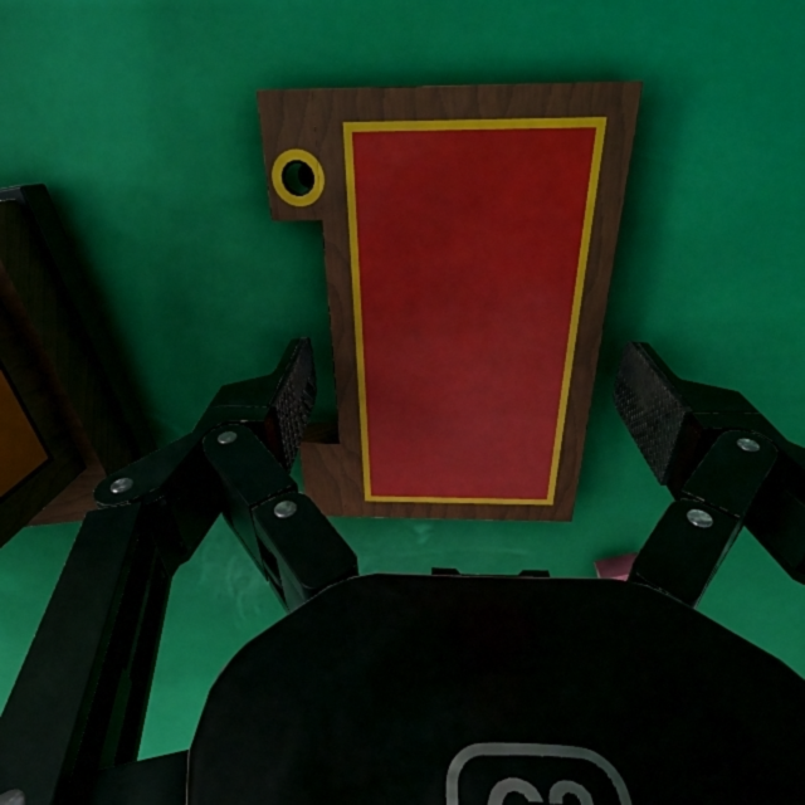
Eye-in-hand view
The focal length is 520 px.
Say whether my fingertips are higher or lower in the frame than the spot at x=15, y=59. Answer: lower
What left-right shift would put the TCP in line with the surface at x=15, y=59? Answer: left by 0.119 meters
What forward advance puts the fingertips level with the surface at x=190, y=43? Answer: 0.008 meters
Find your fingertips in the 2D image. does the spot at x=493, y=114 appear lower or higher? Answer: higher
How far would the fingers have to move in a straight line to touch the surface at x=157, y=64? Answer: 0.111 meters
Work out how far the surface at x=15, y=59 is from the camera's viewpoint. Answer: 0.133 meters
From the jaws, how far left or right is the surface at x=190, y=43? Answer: left by 0.072 meters
